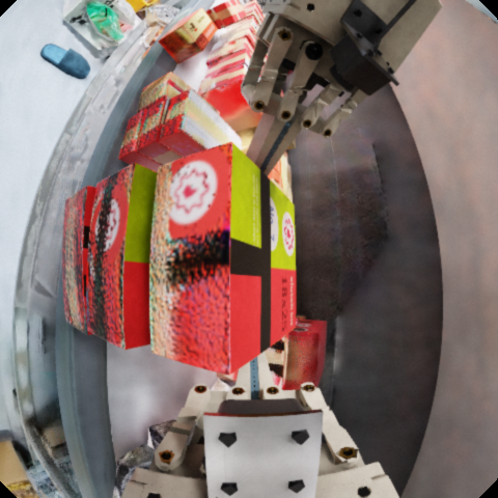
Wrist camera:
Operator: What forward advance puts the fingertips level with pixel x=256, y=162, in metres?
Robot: 0.011 m.
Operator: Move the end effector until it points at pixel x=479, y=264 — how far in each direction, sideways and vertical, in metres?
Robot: Right: 0.407 m, up: 0.040 m.
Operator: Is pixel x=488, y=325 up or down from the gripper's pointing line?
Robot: Down.
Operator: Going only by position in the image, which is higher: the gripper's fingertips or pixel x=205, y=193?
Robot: Pixel x=205, y=193.
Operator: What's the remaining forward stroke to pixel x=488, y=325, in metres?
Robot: 0.056 m.
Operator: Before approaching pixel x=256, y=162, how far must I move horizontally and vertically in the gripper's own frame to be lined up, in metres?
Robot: Right: 0.003 m, up: 0.139 m.
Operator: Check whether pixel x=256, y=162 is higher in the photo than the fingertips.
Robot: Yes.
